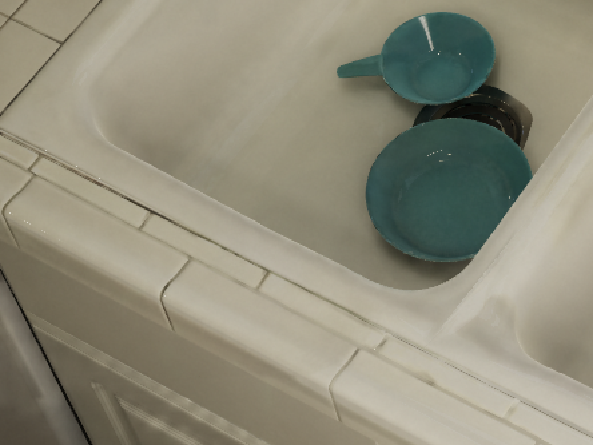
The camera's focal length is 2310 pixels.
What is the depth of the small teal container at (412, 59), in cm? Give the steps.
True size ≈ 11.6 cm
Edge pixels: (364, 58), (495, 58)
Apparent size = 495 - 364 = 131 px
Distance = focal length · true size / apparent size = 2310 · 11.6 / 131 = 204.5 cm
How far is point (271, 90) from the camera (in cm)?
205.9
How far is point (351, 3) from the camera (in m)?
2.112
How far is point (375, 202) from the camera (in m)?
1.962
